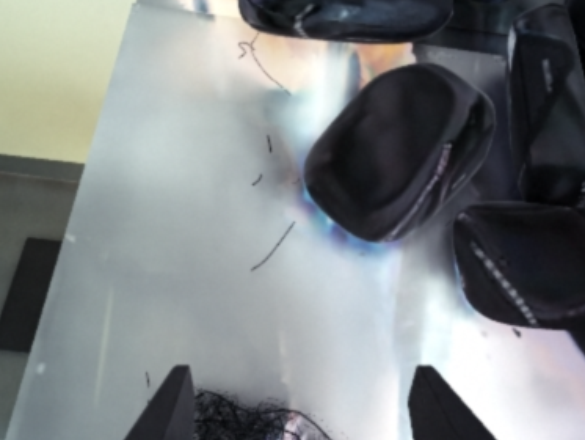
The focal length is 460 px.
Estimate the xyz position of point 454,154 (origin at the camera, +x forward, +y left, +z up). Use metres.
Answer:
(0.267, -0.093, 0.038)

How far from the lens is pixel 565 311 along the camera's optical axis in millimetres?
254

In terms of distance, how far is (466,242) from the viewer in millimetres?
267

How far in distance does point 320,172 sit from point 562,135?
0.437ft

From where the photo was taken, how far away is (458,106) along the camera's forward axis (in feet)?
0.911

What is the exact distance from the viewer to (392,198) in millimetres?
253

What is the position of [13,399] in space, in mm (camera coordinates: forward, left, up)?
(741, 455, -290)

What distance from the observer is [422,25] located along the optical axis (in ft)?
1.022

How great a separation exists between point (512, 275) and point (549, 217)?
0.147ft

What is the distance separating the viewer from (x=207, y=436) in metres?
0.230

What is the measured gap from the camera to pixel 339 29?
302 millimetres

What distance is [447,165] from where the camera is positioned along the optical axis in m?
0.265

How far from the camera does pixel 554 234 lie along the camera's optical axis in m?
0.259

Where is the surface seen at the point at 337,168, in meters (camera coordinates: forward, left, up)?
(0.258, -0.025, 0.029)

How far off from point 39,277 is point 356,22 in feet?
2.443
